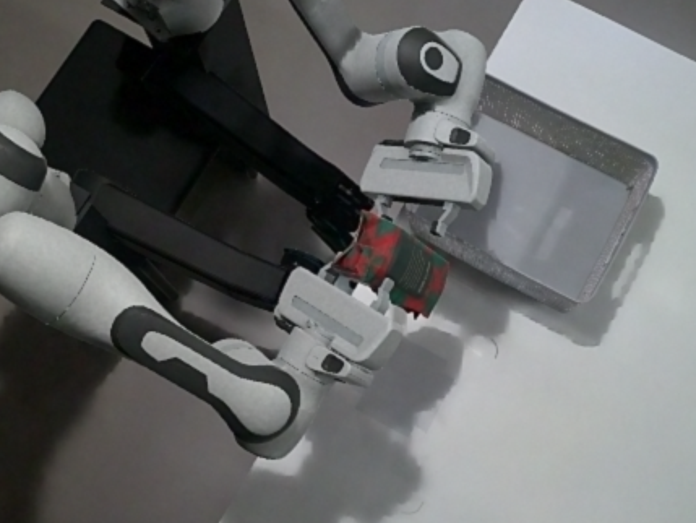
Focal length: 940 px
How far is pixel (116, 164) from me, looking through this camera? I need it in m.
2.02 metres
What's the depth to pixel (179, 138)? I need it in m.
2.03 metres
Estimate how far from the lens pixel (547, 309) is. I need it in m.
1.61 metres
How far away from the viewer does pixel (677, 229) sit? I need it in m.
1.64 metres
